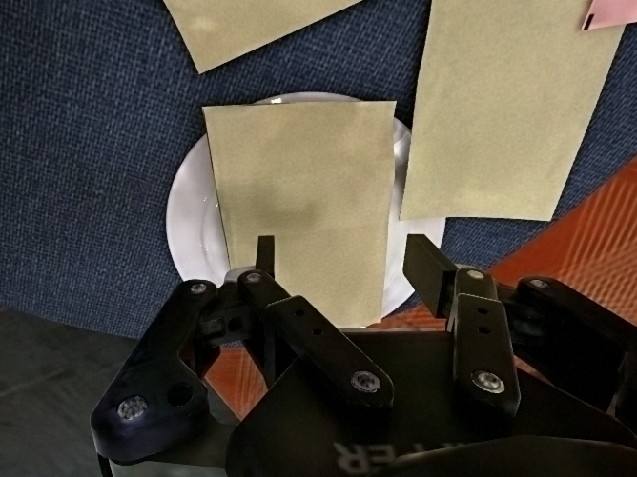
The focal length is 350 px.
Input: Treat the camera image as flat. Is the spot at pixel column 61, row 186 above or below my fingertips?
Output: above
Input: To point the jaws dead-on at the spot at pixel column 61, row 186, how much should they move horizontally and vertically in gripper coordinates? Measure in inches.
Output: 6.7 inches to the left, then 0.5 inches up
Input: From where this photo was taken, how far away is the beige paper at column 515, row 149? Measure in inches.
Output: 8.6 inches
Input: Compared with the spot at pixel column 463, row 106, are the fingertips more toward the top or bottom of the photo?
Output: bottom
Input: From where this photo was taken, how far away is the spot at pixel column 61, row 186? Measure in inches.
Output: 9.1 inches
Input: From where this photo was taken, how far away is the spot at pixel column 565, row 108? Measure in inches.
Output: 8.2 inches
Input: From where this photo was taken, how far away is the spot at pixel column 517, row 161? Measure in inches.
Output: 8.7 inches
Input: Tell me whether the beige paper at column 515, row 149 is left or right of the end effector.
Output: right
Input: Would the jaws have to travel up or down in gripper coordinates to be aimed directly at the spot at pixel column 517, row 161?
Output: up
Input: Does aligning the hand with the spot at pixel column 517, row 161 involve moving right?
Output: yes
